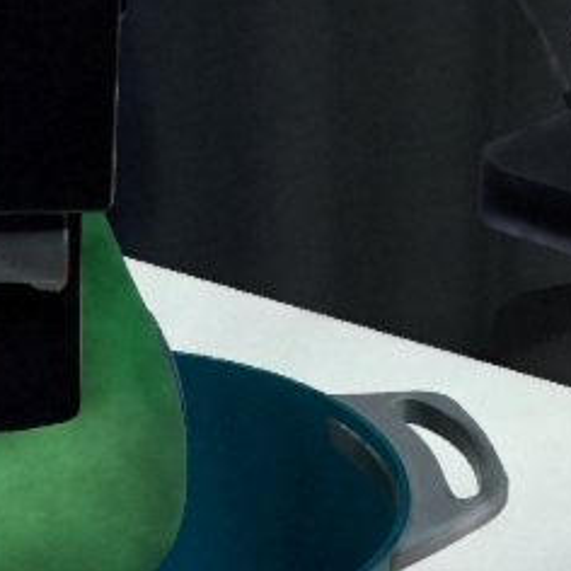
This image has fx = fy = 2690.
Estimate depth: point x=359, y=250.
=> 228.4cm
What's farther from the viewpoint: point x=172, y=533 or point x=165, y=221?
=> Point x=165, y=221
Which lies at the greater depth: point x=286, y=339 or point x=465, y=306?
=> Point x=465, y=306
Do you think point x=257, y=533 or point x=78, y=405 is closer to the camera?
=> Point x=78, y=405
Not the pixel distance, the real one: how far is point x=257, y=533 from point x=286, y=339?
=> 20.5cm
